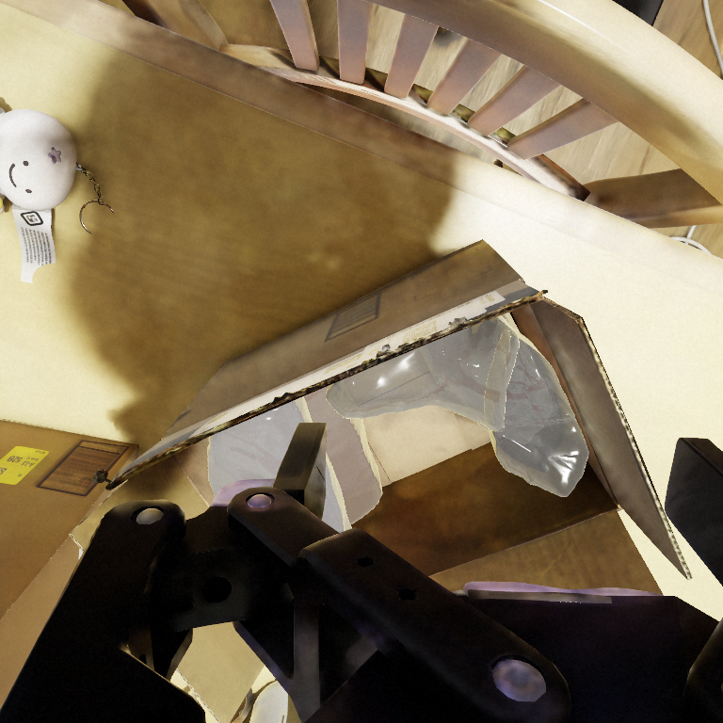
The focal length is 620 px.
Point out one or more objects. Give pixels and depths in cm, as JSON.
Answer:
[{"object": "white plush toy", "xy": [41, 144], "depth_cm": 40.4}]

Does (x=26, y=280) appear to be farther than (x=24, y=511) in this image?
Yes

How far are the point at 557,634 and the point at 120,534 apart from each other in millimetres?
70

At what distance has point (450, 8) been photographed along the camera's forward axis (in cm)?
34.9

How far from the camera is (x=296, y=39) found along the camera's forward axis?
1.669ft

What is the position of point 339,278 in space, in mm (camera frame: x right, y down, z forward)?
(-17, -65, 478)

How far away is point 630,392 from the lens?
0.500m

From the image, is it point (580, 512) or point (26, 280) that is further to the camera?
point (26, 280)

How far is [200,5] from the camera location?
0.519 metres

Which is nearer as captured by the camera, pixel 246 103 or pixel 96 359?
pixel 246 103

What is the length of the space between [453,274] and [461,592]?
0.327 m

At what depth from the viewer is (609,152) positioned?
1.165 m

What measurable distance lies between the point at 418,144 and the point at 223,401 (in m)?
0.229

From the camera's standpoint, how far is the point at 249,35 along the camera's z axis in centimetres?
112.1

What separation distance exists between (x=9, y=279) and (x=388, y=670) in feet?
1.664

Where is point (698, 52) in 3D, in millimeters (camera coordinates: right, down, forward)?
(602, -553, 1103)

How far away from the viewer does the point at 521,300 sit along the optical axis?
0.259 meters

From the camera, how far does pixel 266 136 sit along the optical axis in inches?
17.50
